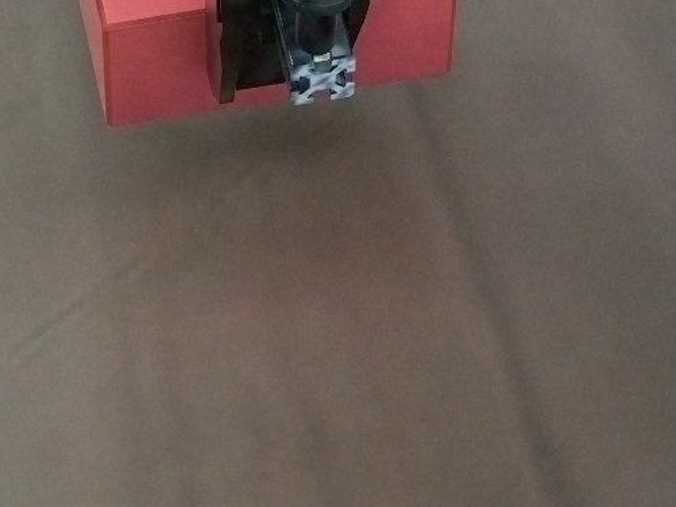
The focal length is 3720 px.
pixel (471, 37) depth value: 681 millimetres
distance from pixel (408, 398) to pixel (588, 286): 39 millimetres
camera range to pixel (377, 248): 658 millimetres
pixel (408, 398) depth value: 642 millimetres
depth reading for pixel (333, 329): 649 millimetres
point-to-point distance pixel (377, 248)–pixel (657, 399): 57 millimetres
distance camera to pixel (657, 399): 641 millimetres
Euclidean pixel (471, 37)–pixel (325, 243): 52 millimetres
